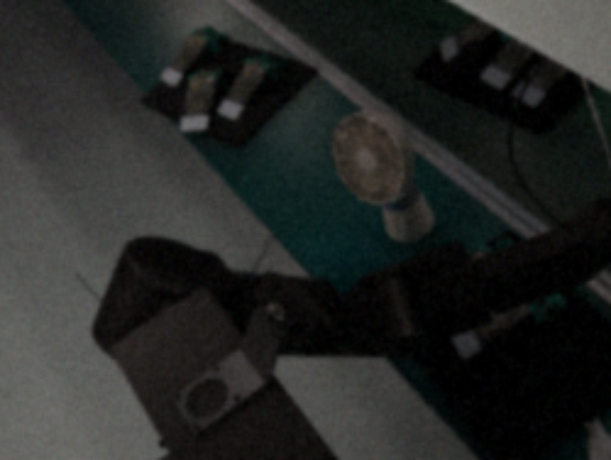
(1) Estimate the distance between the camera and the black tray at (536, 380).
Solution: I'd estimate 132cm.
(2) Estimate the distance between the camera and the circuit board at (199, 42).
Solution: I'd estimate 213cm.
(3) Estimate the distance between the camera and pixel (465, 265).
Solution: I'd estimate 122cm.
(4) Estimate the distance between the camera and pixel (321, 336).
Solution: I'd estimate 81cm.
